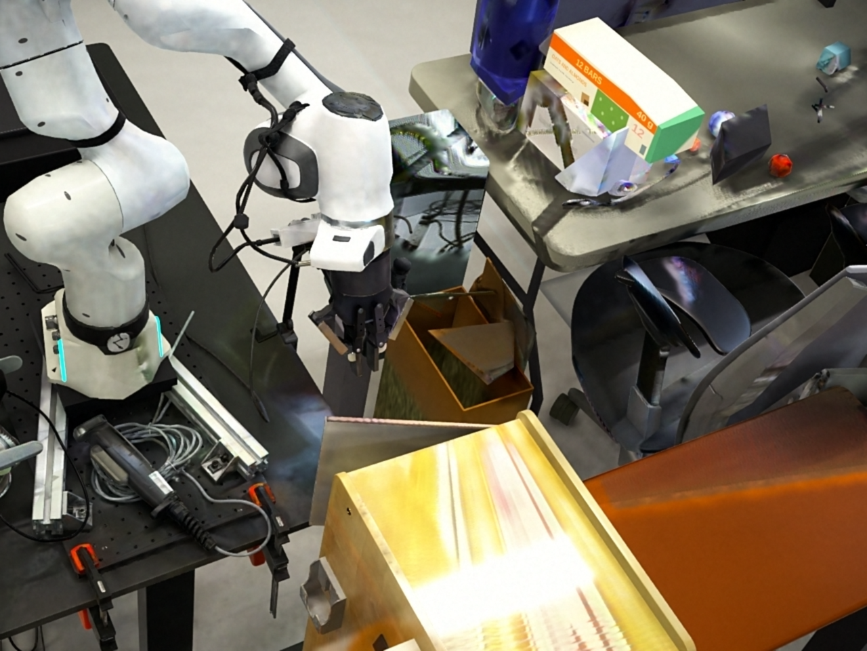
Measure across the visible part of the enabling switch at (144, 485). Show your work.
Physical size ≈ 25.8 cm
Opposite edges: (83, 423), (209, 550)
Size in the image = √((209 - 83)² + (550 - 423)²) = 179 px
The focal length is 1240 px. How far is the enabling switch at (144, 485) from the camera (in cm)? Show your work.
Depth = focal length · physical size / size in the image = 1240 · 25.8 / 179 = 178.7 cm
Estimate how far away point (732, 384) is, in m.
2.087
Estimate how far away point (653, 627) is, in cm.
143.7
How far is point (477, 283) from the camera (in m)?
2.451
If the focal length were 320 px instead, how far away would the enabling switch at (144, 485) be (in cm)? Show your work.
Depth = focal length · physical size / size in the image = 320 · 25.8 / 179 = 46.1 cm
